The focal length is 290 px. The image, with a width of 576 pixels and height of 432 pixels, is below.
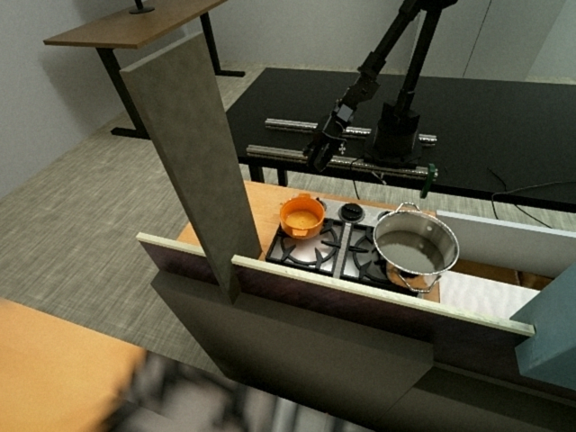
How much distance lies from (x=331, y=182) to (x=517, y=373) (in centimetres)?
147.0

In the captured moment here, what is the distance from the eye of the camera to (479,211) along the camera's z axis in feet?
5.286

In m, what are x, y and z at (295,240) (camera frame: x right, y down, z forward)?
(0.016, 0.053, 0.615)

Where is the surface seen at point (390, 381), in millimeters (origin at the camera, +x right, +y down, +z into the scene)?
(205, 331, 577)

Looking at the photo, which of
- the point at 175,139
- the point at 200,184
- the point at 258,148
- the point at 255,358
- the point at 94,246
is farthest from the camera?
the point at 94,246

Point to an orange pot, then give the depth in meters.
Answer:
(310, 212), 0.635 meters

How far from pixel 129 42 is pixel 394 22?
176.5 cm

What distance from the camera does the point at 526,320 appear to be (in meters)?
0.402

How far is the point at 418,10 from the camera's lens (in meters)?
0.555

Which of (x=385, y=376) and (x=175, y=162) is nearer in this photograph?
(x=175, y=162)

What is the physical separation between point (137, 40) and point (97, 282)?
142.1 centimetres

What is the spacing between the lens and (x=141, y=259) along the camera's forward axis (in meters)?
1.529

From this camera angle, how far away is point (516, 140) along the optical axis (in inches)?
34.06

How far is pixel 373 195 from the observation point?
1.747 metres

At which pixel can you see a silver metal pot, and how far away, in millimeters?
[425, 257], 537 millimeters

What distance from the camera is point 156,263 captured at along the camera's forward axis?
23.61 inches

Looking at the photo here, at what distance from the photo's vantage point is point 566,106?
3.208 feet

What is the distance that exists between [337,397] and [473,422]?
33.3cm

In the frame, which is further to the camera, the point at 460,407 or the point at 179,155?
the point at 460,407
